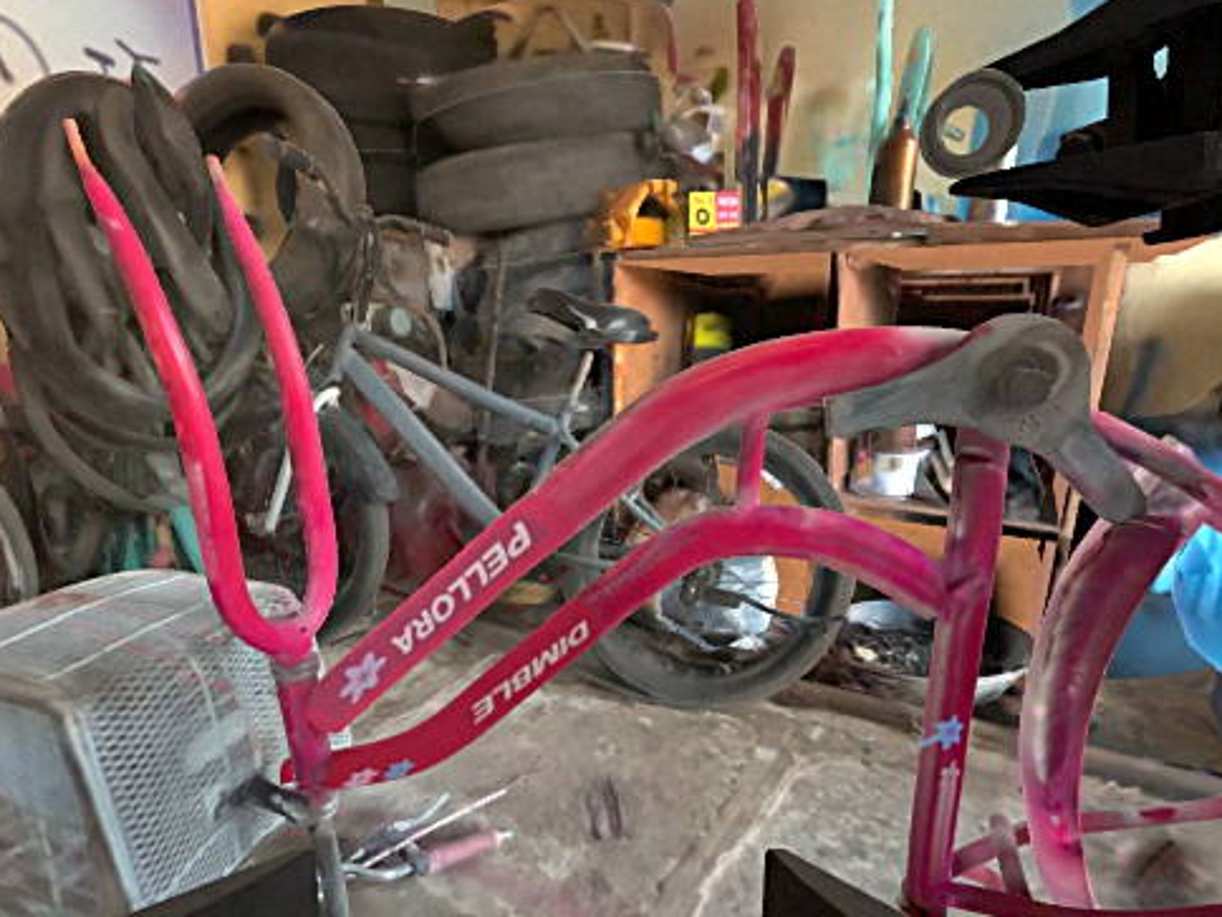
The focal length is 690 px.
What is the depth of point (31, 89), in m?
1.114
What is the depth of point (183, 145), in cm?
119.8
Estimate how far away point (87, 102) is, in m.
1.136
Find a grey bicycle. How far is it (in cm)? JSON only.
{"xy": [354, 455], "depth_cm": 118.7}
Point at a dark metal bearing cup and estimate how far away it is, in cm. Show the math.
Position in the image: (1006, 132)
Opposite edges: (941, 93), (1004, 156)
Size in pixels = √((1004 - 941)² + (156 - 93)²) = 89 px
Real size ≈ 3.3 cm
Depth = focal length · real size / size in pixels = 690 · 3.3 / 89 = 25.6 cm
